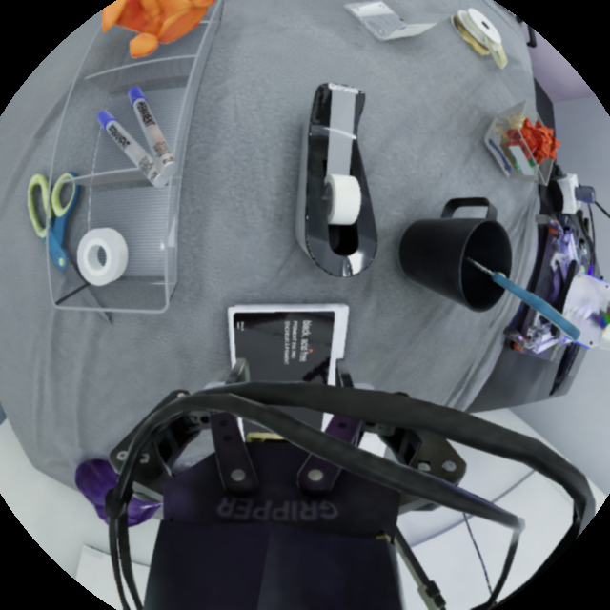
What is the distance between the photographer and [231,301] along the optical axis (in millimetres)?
239

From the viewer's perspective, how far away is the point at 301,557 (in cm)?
3.0

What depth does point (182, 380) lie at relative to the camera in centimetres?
25.2

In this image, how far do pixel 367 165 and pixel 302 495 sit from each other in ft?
0.888

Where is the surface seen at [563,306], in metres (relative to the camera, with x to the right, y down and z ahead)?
(0.536, 0.003, 0.309)

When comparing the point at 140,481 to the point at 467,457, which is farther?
the point at 467,457

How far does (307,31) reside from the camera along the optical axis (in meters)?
0.158

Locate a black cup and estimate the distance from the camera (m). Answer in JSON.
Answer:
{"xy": [446, 272], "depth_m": 0.179}

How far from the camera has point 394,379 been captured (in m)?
0.317

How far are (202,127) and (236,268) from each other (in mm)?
148

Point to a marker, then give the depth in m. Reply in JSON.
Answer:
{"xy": [151, 124], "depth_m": 0.128}

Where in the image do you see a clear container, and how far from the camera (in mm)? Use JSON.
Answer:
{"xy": [503, 132], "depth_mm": 192}

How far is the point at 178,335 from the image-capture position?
0.236m

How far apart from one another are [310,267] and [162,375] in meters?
0.207

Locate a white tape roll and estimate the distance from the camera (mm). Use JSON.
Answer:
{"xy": [111, 271], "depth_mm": 180}

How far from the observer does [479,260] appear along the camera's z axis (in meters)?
0.215

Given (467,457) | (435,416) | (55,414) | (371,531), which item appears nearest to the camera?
(435,416)

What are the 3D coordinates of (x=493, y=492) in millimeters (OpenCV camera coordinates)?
(781, 777, 597)

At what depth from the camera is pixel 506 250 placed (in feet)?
0.579

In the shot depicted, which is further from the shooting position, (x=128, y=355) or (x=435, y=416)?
(x=128, y=355)

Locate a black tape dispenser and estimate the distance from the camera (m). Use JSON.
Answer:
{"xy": [332, 149], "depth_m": 0.167}

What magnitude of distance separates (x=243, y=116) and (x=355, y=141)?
11.1 cm
